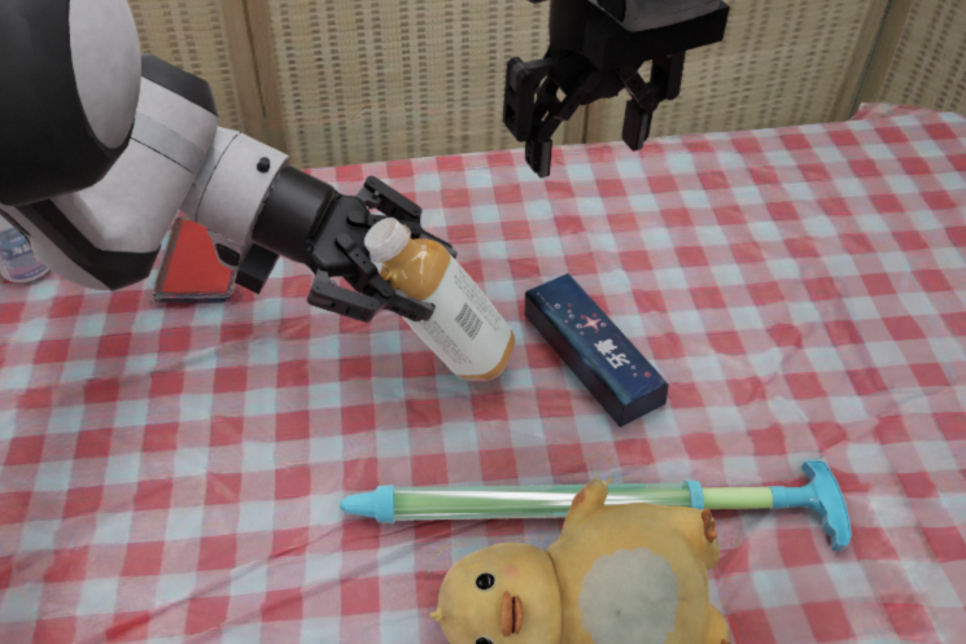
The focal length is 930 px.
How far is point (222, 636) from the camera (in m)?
0.721
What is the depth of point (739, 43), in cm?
145.7
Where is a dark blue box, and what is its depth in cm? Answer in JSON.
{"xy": [646, 391], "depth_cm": 83.6}
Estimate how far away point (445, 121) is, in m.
1.433
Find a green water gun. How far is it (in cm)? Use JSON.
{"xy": [533, 504], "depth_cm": 76.9}
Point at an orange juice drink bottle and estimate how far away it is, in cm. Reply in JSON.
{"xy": [475, 322], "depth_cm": 83.5}
